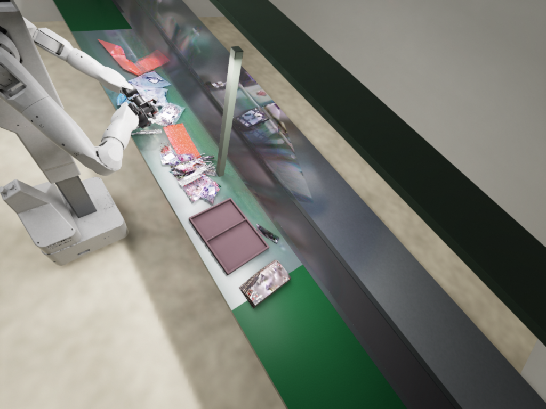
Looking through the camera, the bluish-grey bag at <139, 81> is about 2.09 m away.
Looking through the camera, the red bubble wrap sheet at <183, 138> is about 1.88 m away.
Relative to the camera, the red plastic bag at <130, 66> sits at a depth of 2.13 m.
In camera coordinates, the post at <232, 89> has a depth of 1.26 m.
